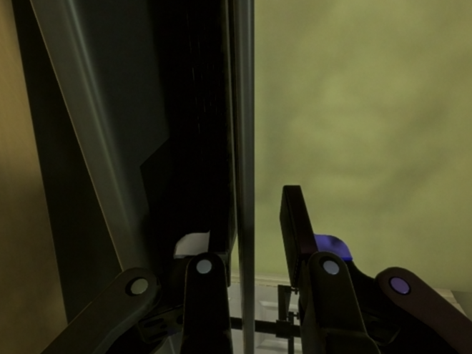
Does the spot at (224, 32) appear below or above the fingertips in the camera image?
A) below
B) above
B
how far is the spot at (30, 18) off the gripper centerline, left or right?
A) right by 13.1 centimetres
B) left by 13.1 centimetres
B
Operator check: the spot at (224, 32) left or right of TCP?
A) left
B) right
A
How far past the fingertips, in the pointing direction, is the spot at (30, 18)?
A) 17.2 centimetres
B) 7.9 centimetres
B
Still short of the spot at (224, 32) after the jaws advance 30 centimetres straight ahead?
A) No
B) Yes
A
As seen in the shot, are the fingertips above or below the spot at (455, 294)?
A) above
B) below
A
